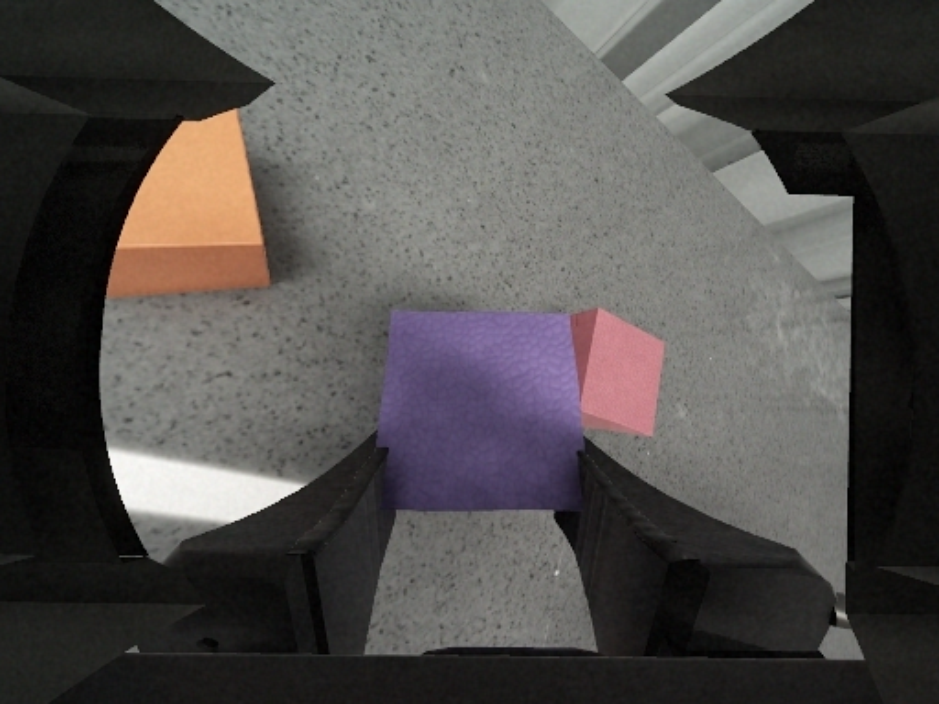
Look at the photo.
How wide does the purple block near (x=481, y=373) measure?
A: 2.4 inches
B: 5.0 inches
C: 10.4 inches
A

Give me the range from the camera to the purple block near (x=481, y=373).
A: 4.4 inches
B: 2.4 inches
C: 1.4 inches
D: 0.8 inches
A

